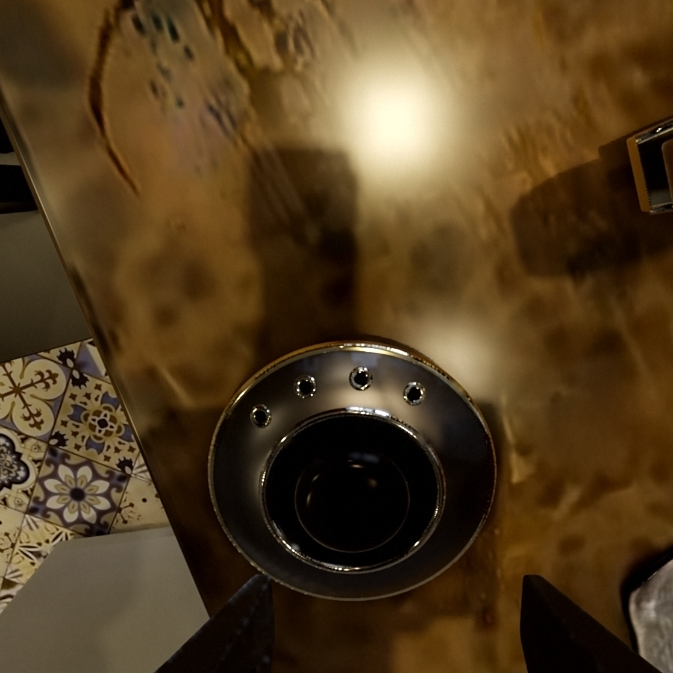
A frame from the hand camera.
Input: Judge whether pixel (143, 140) lies more than 2 inches away from the camera.
Output: yes
Input: So how far away from us is the silver kettle lid near (393, 438) in this picture in inches?
Output: 5.7 inches
Input: I want the one farther from the camera, pixel (644, 454) or pixel (428, 388).
Output: pixel (644, 454)
Input: Judging from the image, how far is pixel (200, 17) from the silver kettle lid near (393, 438) in inches?
Output: 4.6 inches
Input: Depth estimate for pixel (590, 279), please. Use inches.
Output: 5.7 inches
Input: Find the distance between pixel (359, 405) and the camera. Use inches.
Output: 5.3 inches
